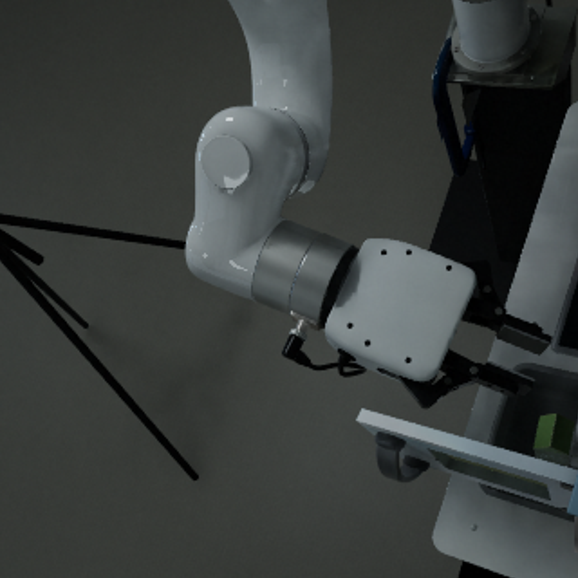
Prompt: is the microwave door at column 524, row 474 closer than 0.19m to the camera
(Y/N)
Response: N

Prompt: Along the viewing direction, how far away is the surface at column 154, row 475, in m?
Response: The depth is 1.81m.

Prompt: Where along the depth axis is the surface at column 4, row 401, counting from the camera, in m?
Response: It's about 2.13m away.

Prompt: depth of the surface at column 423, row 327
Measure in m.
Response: Approximately 0.51m.

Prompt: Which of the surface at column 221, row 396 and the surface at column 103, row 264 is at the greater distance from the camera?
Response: The surface at column 103, row 264 is the more distant one.

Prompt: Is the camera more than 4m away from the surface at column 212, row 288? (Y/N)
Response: N

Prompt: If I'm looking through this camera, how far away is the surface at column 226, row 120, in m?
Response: 0.51m from the camera.

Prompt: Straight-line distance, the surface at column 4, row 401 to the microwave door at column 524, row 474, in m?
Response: approx 2.07m

